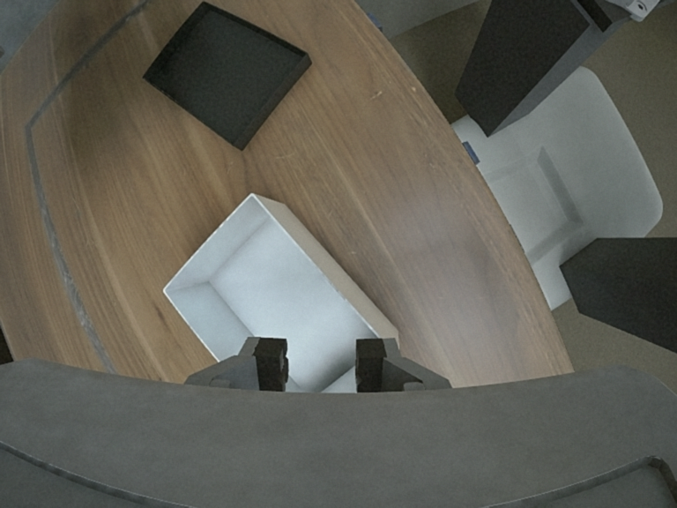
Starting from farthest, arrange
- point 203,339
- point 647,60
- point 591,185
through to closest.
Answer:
point 647,60 → point 591,185 → point 203,339

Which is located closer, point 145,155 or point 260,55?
point 260,55

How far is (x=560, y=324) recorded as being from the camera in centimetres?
109.4

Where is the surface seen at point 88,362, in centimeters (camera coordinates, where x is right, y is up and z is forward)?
(-33.2, -14.4, 36.9)

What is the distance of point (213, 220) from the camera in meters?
0.332

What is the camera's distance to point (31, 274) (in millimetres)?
383

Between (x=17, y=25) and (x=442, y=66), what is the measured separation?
4.161 feet

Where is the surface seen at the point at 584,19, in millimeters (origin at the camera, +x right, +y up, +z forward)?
(282, 268, 268)

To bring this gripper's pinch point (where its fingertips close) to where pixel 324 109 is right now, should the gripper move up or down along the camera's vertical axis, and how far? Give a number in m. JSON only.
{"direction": "up", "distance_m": 0.174}

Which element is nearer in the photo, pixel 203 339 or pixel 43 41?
pixel 203 339

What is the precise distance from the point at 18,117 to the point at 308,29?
512 millimetres

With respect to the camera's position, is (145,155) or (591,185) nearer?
(145,155)

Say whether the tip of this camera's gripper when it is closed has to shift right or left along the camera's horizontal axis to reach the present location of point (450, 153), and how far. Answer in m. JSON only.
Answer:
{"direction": "right", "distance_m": 0.108}

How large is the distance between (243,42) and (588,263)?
0.765 metres

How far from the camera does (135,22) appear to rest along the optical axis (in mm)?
343

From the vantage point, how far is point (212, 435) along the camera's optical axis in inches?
2.39

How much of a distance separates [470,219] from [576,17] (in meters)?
0.294

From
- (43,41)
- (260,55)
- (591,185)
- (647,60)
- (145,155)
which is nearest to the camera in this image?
(260,55)

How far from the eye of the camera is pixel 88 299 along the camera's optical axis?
1.192 ft

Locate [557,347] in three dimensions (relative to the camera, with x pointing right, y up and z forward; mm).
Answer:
(213, -90, 288)

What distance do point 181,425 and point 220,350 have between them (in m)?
0.216

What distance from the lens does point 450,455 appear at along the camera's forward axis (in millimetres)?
56

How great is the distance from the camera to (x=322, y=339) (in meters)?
0.318

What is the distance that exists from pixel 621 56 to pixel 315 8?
1548mm

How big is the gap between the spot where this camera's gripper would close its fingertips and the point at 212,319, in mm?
188

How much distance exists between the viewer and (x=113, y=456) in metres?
0.050

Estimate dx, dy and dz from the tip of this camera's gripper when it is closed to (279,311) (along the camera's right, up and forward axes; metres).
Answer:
(-0.048, -0.016, 0.191)
